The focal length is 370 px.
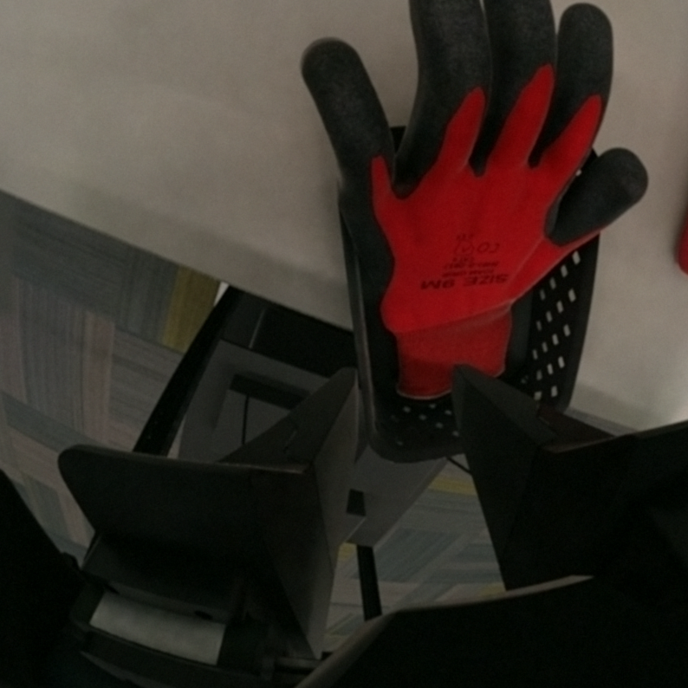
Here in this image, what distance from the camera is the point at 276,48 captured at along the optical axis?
0.527 feet

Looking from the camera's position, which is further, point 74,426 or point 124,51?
point 74,426

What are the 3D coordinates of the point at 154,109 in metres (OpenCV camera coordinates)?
(-0.116, -0.135, 0.172)

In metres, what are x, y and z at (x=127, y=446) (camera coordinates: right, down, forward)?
(-0.876, 0.430, 1.315)

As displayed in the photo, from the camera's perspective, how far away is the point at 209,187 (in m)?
0.20

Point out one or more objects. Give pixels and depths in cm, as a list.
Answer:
- red glove [489, 222]: 14.2 cm

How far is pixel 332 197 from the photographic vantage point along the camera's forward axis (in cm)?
20.6

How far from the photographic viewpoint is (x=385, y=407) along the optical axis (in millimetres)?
264

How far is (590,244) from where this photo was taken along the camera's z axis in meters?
0.17

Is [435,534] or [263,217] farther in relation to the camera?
[435,534]

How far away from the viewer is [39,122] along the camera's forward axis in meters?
0.16

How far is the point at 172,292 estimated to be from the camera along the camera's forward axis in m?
1.01

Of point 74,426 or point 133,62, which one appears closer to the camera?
point 133,62

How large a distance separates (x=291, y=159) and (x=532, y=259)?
0.473ft

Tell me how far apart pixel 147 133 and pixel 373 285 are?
17.2 cm

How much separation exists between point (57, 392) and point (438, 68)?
1.63m

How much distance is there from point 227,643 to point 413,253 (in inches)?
5.88

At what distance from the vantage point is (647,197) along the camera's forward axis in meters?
0.20
